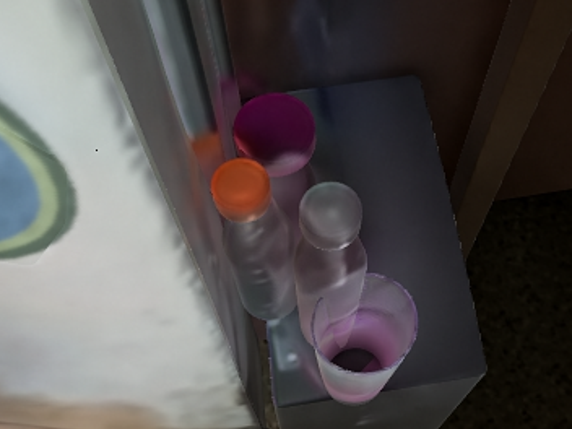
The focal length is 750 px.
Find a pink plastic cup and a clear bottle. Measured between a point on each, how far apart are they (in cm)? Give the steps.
Pink plastic cup: at (374, 333), depth ≈ 57.0 cm
Clear bottle: at (319, 275), depth ≈ 46.0 cm
Difference across the image ≈ 6.2 cm
Depth difference = 57.0 − 46.0 = 11.0 cm
Total distance = √(difference across the image² + depth difference²) = √(6.2² + 11.0²) = 12.6 cm
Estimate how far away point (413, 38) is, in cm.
66.6
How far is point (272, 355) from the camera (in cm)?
60.9
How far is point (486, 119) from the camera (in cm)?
66.3
